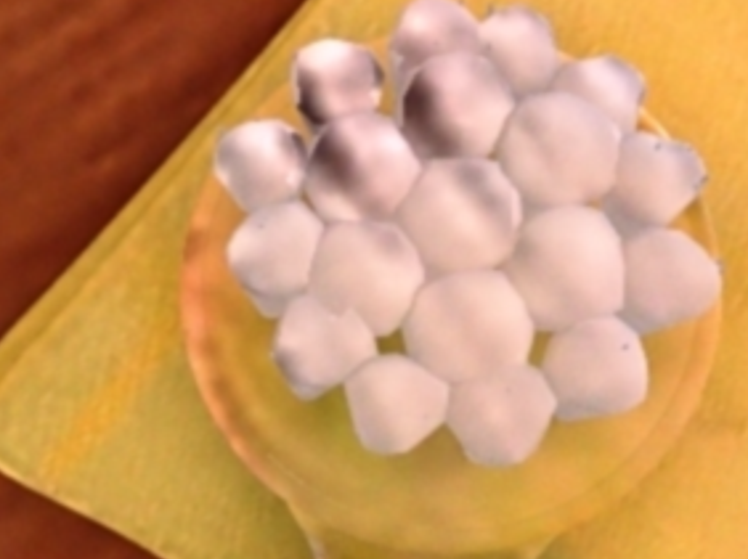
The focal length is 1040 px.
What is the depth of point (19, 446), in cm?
9.9
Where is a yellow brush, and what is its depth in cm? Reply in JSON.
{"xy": [510, 192], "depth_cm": 6.5}
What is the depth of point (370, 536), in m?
0.074
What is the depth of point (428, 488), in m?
0.075
